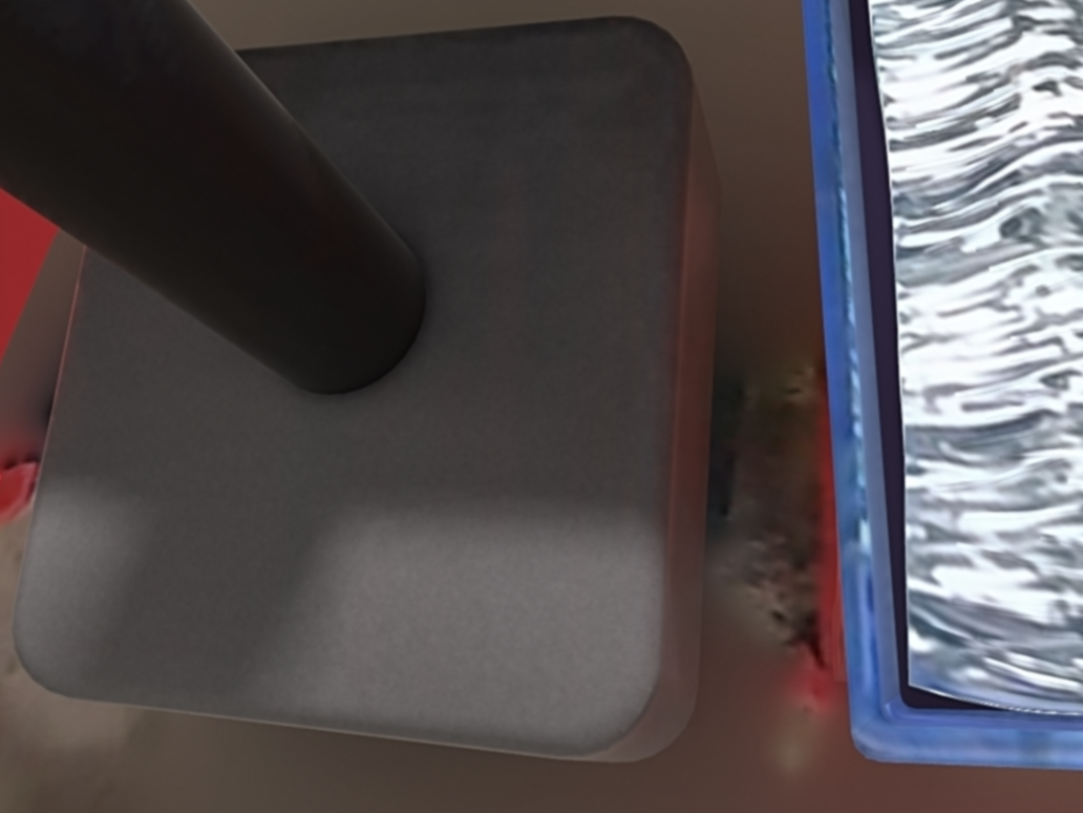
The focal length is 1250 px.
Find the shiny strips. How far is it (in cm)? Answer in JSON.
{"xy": [1017, 367], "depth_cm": 50.6}
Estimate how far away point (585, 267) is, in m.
0.846
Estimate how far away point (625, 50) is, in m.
0.885
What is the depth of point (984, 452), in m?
0.502
